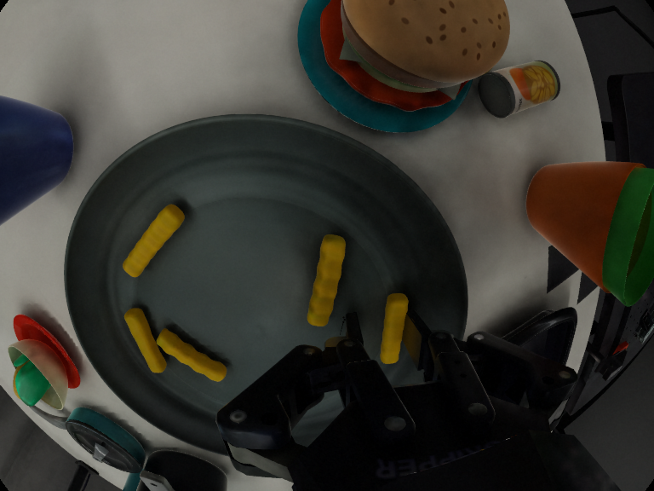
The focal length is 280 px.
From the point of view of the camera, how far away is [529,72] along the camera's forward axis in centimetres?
10.5

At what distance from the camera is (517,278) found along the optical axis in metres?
0.184

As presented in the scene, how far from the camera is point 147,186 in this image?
0.407 feet

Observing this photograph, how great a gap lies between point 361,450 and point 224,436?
0.139 ft

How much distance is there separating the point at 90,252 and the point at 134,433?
0.840ft

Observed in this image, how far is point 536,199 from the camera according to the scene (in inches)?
5.74

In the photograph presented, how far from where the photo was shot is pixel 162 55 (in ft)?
0.357

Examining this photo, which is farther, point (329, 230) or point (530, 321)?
point (530, 321)

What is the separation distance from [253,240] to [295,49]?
10.6 cm

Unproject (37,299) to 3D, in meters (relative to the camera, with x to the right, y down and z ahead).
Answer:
(-0.262, 0.049, 0.149)

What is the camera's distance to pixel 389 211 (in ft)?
0.470

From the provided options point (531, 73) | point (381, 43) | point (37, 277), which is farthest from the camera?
point (37, 277)

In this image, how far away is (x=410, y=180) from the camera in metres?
0.111

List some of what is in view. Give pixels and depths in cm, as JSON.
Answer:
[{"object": "pan lid", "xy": [116, 453], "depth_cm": 19.6}, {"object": "small can", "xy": [513, 83], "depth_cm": 10.7}, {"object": "yellow fry", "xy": [397, 318], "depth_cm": 15.8}, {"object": "orange cup", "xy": [558, 202], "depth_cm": 12.3}, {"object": "beige toy bowl", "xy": [44, 363], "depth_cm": 13.4}]

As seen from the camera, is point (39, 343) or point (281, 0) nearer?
point (281, 0)

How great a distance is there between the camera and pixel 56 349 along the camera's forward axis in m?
0.163

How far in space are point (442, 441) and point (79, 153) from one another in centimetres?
22.9

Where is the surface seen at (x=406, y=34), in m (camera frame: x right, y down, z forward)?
(0.026, -0.068, 0.068)
